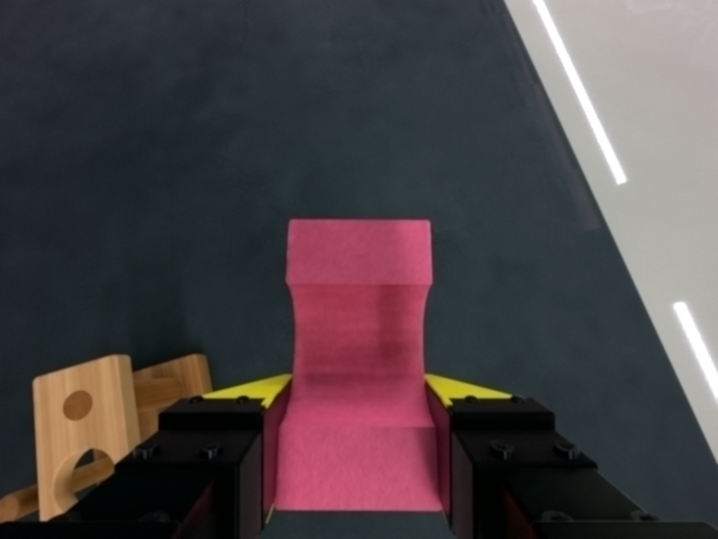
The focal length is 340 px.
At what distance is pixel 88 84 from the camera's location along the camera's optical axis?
281mm

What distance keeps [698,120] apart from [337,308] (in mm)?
1677

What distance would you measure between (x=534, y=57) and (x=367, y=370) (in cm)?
153.0

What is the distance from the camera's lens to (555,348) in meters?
0.229

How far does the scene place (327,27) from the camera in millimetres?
300

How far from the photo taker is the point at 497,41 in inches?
11.73

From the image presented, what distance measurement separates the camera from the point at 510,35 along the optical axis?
11.82 inches

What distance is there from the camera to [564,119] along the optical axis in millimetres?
1171

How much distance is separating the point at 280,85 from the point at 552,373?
0.299 metres

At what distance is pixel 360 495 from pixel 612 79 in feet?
5.343

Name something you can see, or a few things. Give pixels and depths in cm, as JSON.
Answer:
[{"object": "pink holder block", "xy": [362, 356], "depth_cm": 11.2}]

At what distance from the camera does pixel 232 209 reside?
0.829 ft

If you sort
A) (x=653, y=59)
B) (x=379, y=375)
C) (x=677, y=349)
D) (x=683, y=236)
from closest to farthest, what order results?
(x=379, y=375), (x=677, y=349), (x=683, y=236), (x=653, y=59)

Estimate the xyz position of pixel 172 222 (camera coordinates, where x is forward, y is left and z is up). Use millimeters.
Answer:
(249, 137, 35)

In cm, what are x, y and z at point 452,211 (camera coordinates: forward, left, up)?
(25.4, -7.0, 4.3)

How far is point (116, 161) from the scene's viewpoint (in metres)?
0.262

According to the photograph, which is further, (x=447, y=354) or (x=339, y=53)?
(x=339, y=53)

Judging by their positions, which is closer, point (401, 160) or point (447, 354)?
point (447, 354)
